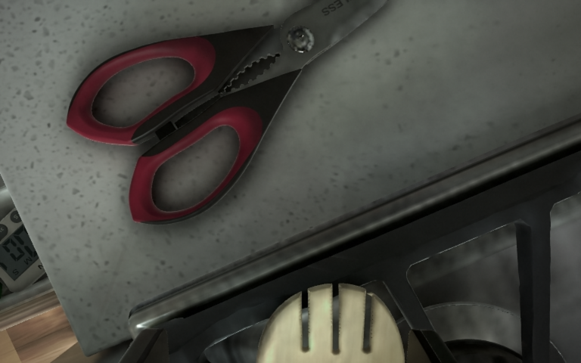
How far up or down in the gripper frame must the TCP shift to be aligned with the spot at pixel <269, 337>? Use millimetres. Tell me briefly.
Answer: It's 17mm down.
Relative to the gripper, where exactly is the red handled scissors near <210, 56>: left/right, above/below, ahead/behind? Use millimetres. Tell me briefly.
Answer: You'd move 40mm to the left, 99mm up and 89mm forward.
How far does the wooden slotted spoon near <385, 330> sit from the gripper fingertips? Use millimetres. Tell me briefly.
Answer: Estimated at 48mm.
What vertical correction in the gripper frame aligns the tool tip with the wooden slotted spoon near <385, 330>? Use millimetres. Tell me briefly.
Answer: Shift 14mm down.
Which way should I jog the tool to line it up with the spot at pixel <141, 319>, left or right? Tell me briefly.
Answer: Left, no doubt.
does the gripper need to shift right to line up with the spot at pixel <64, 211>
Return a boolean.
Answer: false
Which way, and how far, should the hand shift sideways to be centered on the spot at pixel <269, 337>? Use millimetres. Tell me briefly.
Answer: That's 8mm to the left.
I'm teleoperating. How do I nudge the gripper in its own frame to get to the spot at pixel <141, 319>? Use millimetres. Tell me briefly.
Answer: Go 79mm to the left, 37mm down and 69mm forward.
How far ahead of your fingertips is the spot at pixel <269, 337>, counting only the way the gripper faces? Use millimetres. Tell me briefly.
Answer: 25mm ahead.
